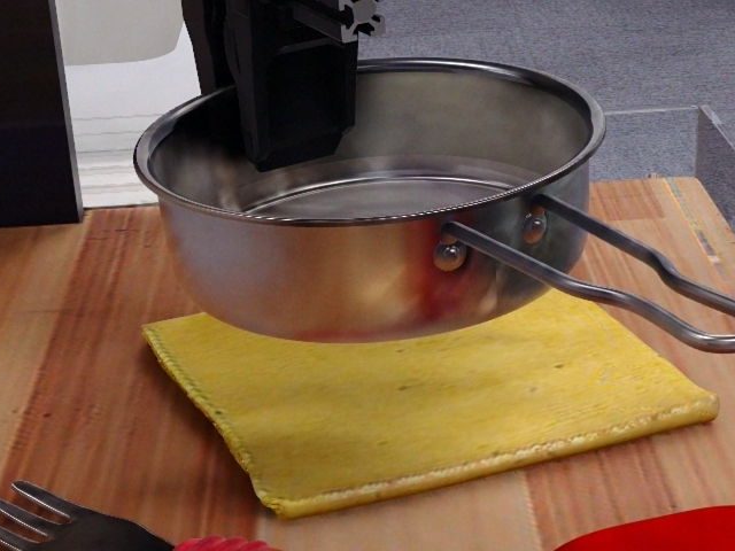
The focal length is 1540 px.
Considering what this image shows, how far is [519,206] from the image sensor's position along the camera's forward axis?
29.5 cm

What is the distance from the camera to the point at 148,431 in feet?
1.23

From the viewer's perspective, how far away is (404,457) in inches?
13.64

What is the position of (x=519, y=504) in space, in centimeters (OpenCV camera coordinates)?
(3.3, 5.0, 33.7)

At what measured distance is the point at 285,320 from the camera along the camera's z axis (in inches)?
11.79

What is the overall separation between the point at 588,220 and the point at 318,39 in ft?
0.30

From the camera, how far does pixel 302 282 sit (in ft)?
0.96

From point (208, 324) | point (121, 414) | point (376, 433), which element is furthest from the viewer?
point (208, 324)

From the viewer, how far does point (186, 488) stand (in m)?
0.35

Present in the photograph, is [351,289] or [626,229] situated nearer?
[351,289]

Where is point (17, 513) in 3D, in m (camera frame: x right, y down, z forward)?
(-0.077, 0.052, 0.339)

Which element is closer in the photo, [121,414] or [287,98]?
[287,98]

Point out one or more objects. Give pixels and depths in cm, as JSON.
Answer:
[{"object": "silver metal pot", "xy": [486, 185], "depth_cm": 36.8}]

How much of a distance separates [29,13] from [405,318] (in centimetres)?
22.8

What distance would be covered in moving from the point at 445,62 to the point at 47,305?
0.15 meters

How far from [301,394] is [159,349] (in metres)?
0.05

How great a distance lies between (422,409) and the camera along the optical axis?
0.37 m

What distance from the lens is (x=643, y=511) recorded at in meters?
0.33
